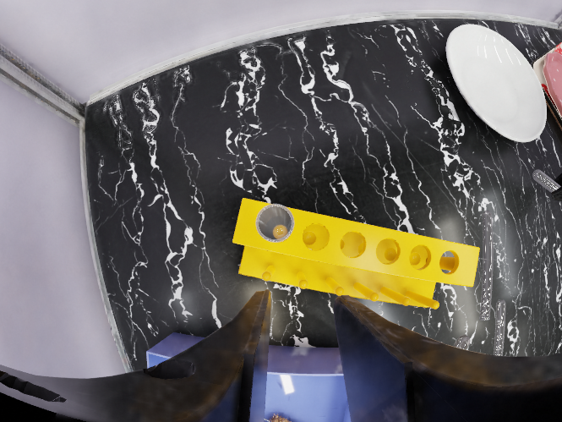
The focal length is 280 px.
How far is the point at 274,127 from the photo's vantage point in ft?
1.097

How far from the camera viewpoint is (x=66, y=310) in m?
0.283

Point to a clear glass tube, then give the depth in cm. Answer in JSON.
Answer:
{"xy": [275, 232], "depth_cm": 30.6}

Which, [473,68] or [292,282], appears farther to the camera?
[473,68]

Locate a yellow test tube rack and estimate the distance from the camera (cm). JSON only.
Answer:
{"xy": [402, 275], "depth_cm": 22.2}

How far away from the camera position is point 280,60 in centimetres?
34.6

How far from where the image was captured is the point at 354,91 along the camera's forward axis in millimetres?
337

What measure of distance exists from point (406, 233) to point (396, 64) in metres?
0.263

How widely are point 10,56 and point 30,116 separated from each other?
9.9 centimetres

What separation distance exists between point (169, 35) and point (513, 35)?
64.7 cm

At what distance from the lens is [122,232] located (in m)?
0.326

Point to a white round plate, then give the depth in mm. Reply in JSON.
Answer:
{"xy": [521, 112], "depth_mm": 316}

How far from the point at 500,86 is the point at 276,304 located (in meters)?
0.478

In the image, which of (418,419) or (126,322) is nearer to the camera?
(418,419)

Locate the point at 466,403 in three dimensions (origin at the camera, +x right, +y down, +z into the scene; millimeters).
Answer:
(27, 28, 28)

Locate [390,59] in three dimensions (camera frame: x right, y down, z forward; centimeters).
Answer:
(15.9, -21.7, 34.2)

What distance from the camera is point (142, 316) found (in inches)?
12.33

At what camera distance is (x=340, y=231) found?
0.747 ft

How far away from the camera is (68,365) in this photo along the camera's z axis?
0.812 feet

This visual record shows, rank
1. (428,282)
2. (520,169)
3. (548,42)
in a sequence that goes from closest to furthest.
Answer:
(428,282) < (520,169) < (548,42)
